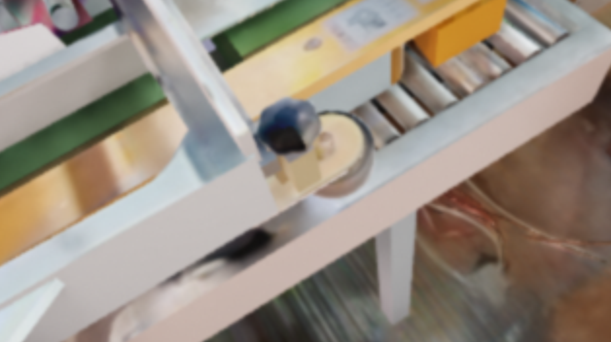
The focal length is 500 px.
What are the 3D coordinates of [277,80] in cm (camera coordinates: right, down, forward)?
(-2.8, -8.5, 49.7)

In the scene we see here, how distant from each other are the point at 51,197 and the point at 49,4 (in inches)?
7.28

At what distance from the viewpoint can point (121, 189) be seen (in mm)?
457

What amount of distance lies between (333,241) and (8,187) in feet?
1.08

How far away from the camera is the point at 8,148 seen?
0.50 m

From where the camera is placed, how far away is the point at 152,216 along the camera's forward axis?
343 mm

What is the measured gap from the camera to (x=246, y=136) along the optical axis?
34.0 centimetres

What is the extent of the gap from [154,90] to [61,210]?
148 millimetres

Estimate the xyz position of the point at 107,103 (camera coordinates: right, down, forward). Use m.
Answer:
(-0.200, -0.065, 0.512)

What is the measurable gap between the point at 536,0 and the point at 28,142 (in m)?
0.60

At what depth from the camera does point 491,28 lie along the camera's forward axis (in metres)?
0.58

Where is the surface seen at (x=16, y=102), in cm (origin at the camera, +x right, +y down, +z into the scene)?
(-26.1, -6.0, 45.8)

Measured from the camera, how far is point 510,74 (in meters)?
0.57

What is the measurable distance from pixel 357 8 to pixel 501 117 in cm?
19.2

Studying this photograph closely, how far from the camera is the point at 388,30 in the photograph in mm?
509

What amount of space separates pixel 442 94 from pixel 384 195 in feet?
0.44

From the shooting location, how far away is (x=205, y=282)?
0.49m

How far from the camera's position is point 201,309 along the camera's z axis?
504 mm
